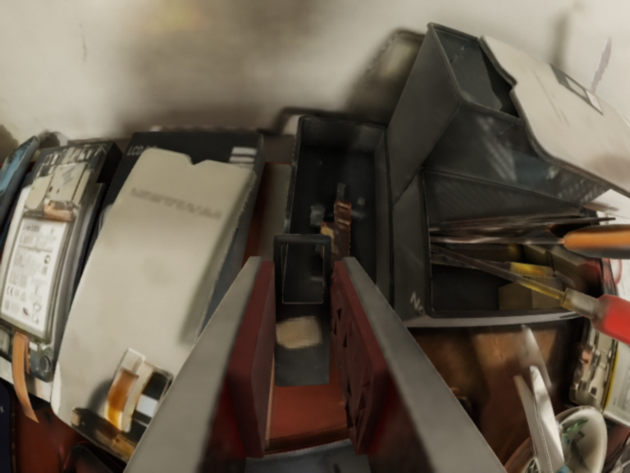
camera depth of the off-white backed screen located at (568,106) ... 7.5 centimeters
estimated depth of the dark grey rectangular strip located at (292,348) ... 7.6 centimeters
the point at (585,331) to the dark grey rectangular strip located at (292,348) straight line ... 20.8 centimeters
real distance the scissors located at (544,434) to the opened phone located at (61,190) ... 30.3 centimeters
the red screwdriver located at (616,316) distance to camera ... 6.4 centimeters
